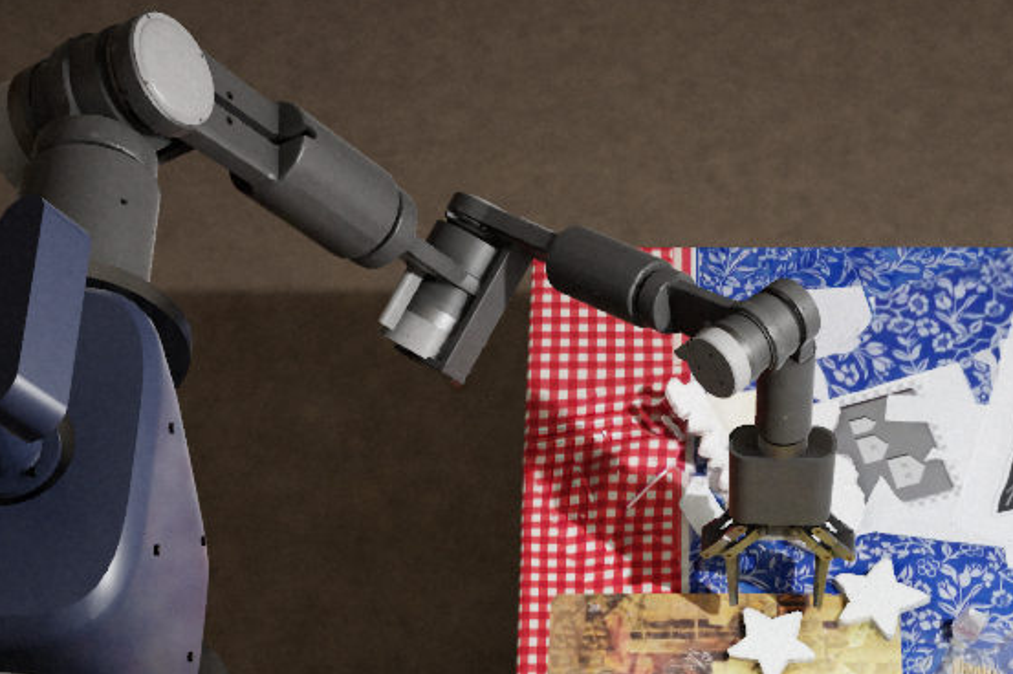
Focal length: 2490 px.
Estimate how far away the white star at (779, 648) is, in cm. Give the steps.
Physical size ≈ 7.0 cm
Opposite edges: (734, 645), (812, 651)
Size in pixels = √((812 − 734)² + (651 − 645)²) = 78 px
Depth = focal length × physical size ÷ size in pixels = 2490 × 7.0 ÷ 78 = 223.5 cm
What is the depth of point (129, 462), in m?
1.628
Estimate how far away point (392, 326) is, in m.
2.140
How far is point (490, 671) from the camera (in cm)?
311.1
